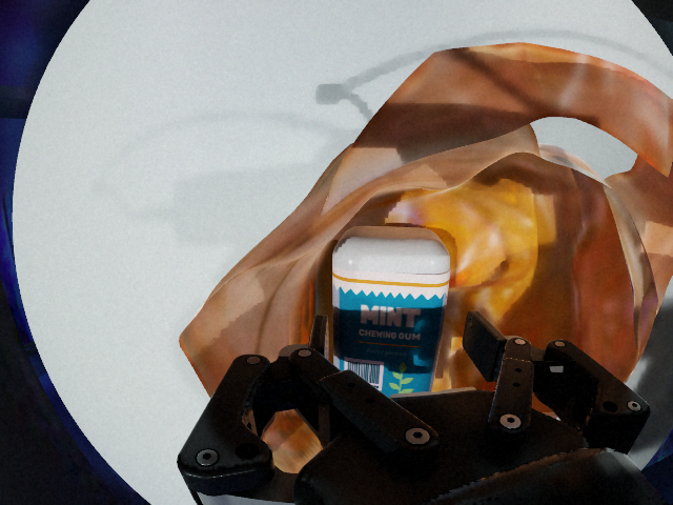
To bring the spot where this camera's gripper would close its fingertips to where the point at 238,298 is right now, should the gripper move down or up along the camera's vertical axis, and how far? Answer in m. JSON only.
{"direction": "up", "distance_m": 0.020}

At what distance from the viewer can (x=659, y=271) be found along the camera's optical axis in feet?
0.26

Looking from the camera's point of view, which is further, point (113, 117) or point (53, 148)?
point (53, 148)

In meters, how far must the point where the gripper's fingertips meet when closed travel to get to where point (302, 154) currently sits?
0.11

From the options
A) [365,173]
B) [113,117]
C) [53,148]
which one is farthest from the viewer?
[53,148]

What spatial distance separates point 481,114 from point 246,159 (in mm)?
156

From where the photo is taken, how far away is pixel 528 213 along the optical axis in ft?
0.48

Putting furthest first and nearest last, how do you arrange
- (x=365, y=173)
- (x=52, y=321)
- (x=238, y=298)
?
1. (x=52, y=321)
2. (x=238, y=298)
3. (x=365, y=173)

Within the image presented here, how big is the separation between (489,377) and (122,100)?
331mm

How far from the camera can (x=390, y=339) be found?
14.2cm

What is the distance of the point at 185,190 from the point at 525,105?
0.21 meters

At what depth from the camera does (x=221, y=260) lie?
8.27 inches

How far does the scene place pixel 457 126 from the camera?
0.07 metres

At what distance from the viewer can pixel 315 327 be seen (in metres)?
0.14

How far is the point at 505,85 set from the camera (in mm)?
68

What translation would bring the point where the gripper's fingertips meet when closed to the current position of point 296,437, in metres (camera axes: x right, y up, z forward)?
(-0.059, -0.079, 0.010)

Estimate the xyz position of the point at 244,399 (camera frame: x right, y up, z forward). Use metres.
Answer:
(-0.027, -0.044, 0.083)

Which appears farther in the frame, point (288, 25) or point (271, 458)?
point (288, 25)

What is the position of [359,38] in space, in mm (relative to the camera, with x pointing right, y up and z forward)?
(14, 130, 158)

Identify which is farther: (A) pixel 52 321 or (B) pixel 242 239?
(A) pixel 52 321

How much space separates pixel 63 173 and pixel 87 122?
0.07 metres

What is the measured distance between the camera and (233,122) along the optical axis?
0.613 feet

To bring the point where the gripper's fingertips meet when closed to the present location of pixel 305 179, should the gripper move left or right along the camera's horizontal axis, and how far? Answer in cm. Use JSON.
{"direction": "left", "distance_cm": 5.2}

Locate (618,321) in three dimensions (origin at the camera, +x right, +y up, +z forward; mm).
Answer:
(133, -32, 101)

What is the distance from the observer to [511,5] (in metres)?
0.13

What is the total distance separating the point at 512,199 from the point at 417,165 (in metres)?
0.08

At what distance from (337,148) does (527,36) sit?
0.14m
